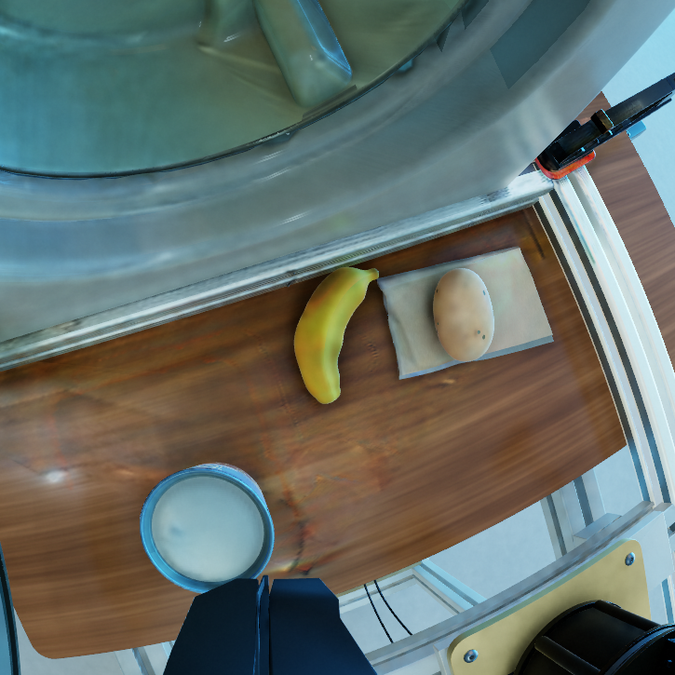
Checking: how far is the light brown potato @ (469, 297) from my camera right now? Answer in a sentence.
The depth is 311 millimeters.
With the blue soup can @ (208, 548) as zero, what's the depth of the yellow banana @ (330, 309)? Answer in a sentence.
That's about 80 millimeters.
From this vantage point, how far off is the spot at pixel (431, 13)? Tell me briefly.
Somewhere near 190 millimeters.
